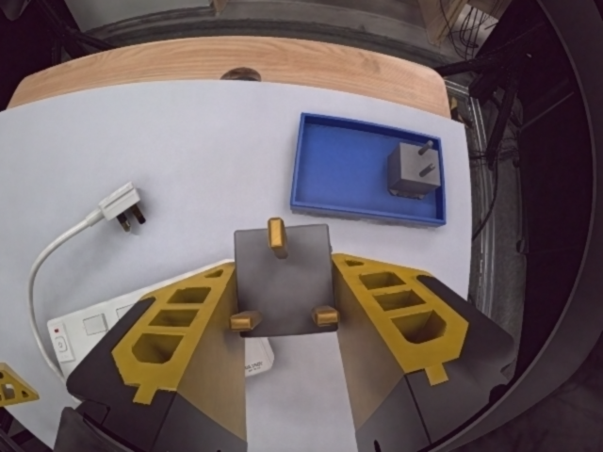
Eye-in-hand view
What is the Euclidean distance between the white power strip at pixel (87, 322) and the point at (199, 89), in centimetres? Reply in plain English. Roughly 24.4cm in a straight line.
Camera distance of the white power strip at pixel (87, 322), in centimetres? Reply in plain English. 15.9cm or so.
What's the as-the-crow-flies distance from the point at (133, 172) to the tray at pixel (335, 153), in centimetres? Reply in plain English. About 19.0cm.
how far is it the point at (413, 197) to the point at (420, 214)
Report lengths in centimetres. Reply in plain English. Roughly 1.6cm.
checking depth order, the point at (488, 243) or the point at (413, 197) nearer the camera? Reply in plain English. Pretty sure it's the point at (413, 197).
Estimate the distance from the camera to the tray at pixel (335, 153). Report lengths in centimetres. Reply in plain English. Approximately 21.7cm.
